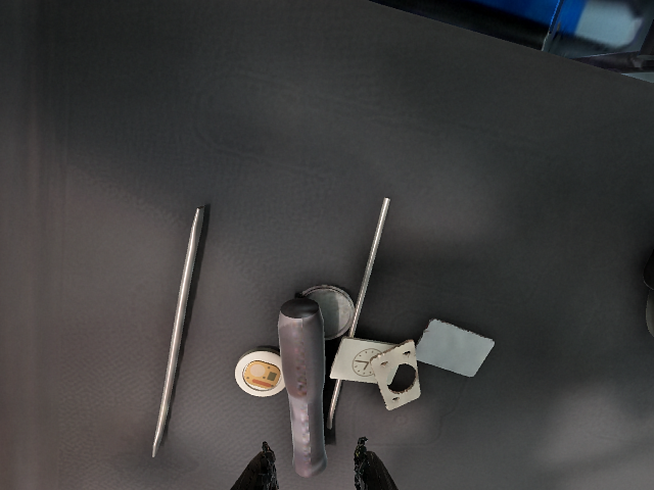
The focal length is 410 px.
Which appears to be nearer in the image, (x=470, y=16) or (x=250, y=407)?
(x=250, y=407)

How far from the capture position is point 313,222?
0.489 ft

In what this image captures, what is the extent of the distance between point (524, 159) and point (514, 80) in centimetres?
2.7

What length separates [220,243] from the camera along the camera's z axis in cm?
15.0

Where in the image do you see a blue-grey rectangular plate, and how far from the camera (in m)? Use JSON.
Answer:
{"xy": [454, 350], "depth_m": 0.168}

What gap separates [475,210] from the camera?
15.1 centimetres

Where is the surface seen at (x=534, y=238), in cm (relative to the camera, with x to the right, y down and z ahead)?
(7.9, -0.3, 15.6)

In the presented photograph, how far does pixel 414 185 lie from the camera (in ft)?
0.480

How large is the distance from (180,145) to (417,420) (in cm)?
15.0

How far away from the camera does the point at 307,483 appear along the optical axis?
192 mm

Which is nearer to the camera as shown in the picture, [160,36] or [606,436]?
[160,36]

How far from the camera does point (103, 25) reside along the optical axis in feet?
0.409

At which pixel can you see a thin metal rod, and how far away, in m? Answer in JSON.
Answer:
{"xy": [363, 286], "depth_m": 0.155}

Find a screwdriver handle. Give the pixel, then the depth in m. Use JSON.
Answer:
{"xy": [311, 368], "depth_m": 0.148}

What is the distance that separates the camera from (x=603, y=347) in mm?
174

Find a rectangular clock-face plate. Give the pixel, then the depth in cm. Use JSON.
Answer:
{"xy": [352, 360], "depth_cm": 16.3}

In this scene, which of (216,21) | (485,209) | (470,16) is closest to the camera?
(216,21)

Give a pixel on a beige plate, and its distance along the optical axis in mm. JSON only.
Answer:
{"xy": [412, 392], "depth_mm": 174}

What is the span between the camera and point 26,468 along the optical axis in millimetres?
178

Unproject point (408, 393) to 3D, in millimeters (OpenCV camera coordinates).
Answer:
(34, 63, 174)

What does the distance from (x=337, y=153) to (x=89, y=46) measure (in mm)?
84

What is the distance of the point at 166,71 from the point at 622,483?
10.70 inches
